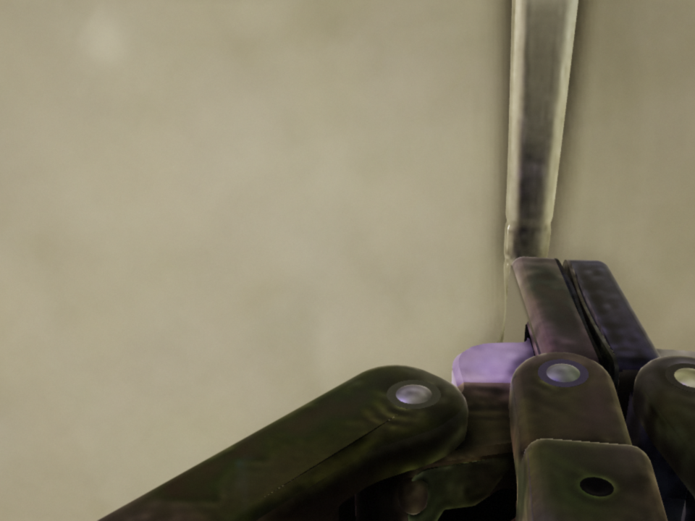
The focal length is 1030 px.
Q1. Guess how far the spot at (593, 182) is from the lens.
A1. ~7.9 inches

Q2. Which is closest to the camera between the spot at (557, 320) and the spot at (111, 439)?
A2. the spot at (557, 320)

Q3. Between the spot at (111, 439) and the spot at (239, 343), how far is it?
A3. ~1.5 inches

